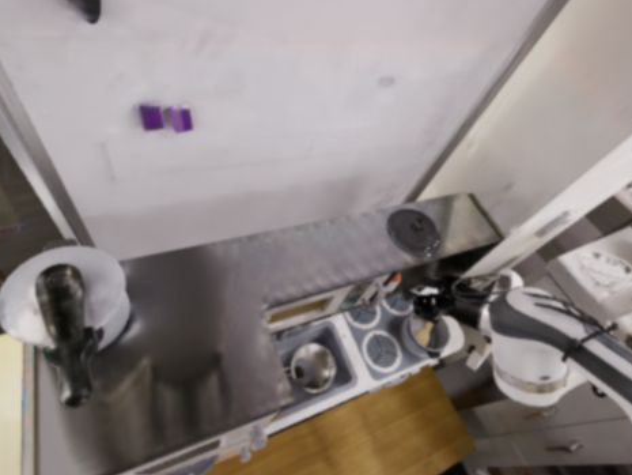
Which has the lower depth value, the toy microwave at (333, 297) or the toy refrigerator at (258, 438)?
The toy refrigerator
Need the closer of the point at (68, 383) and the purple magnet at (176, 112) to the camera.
The point at (68, 383)
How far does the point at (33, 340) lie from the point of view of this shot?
15.1 inches
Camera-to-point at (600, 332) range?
16.3 inches
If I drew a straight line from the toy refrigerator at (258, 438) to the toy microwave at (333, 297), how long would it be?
10.6 inches
